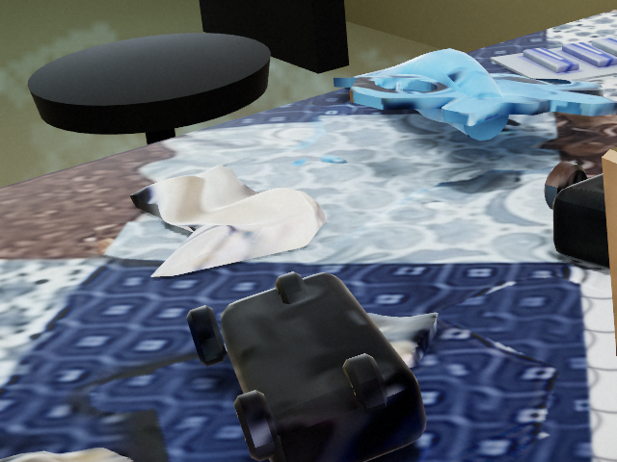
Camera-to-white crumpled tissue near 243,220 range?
56 centimetres.

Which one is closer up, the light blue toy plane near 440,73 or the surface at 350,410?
The surface at 350,410.

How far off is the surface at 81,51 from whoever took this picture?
205 centimetres.

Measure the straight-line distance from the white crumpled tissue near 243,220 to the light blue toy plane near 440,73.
14 centimetres.

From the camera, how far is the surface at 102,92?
180 centimetres.

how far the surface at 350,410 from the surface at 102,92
149 centimetres.

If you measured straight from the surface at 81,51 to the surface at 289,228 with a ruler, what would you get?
159 centimetres.

